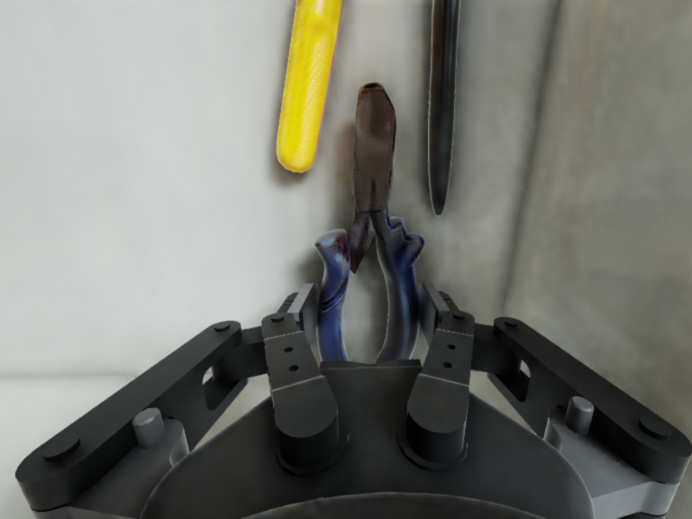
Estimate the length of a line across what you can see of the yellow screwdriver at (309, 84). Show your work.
Actual span: about 1.9 cm
Edges: (285, 81), (328, 87)
Span in pixels = sqrt((328 - 285)^2 + (87 - 81)^2) = 43 px
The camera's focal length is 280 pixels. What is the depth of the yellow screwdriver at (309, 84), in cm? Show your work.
Distance = focal length * actual span / span in pixels = 280 * 1.9 / 43 = 12.4 cm
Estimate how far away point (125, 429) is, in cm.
6.1
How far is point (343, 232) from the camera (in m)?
0.131
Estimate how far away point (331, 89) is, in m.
0.139
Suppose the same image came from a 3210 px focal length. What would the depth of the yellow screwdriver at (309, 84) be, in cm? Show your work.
Distance = focal length * actual span / span in pixels = 3210 * 1.9 / 43 = 141.8 cm
